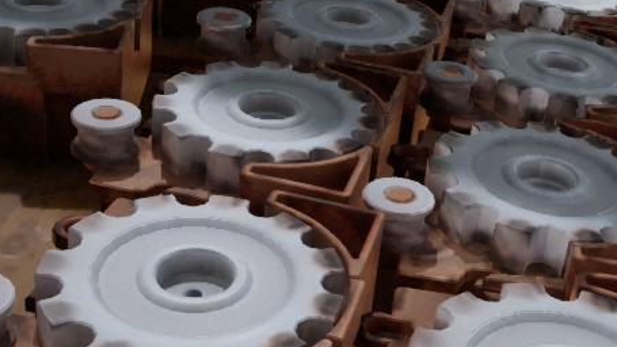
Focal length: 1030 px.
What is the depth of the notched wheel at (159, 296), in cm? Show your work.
True span ≈ 4.4 cm
Edge pixels: (36, 335), (315, 248)
Apparent span = √((315 − 36)² + (335 − 248)²) = 292 px
Distance = focal length × true span / apparent span = 1030 × 4.4 / 292 = 15.5 cm
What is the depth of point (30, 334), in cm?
15.2
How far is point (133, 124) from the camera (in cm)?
19.7
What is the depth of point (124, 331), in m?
0.14
